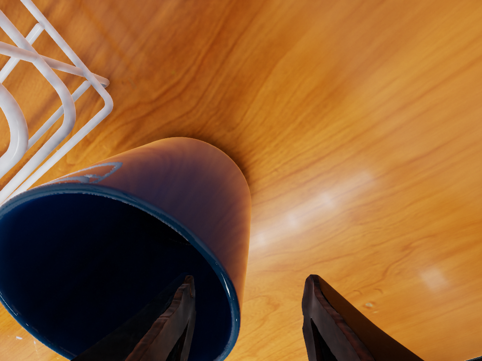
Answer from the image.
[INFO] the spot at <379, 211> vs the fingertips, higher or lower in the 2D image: higher
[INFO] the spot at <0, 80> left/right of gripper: left
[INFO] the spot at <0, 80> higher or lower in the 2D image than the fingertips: higher
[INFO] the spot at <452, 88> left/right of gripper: right
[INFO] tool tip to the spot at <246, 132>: 86 mm
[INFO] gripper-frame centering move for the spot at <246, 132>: left 1 mm and up 51 mm
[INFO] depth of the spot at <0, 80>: 113 mm
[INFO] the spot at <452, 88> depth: 116 mm
